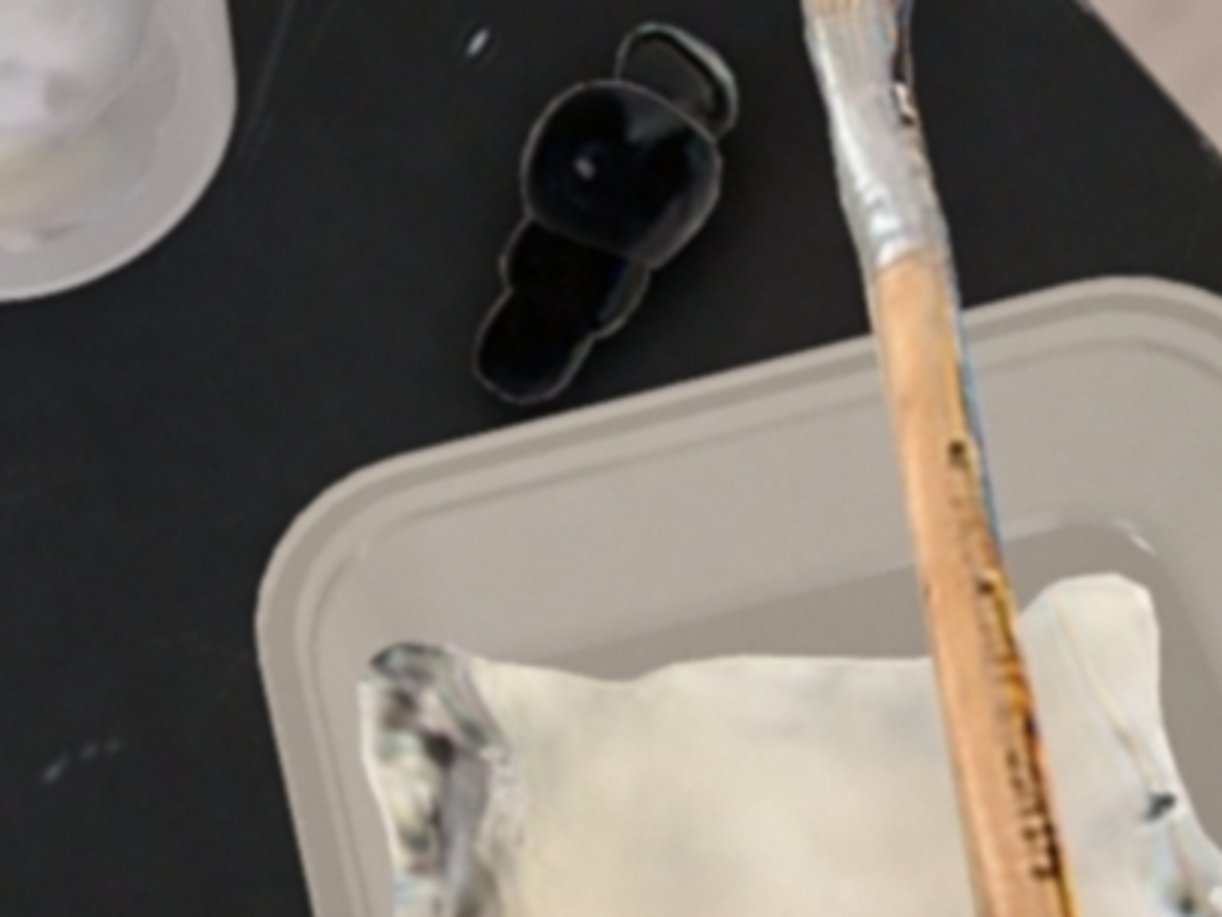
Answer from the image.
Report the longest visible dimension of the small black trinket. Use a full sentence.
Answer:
The real-world length of the small black trinket comes to approximately 2.0 inches.
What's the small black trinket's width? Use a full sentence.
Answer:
The width of the small black trinket is 0.9 inches.
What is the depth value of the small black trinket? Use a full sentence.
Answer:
From the lens, the small black trinket is about 13.9 inches away.
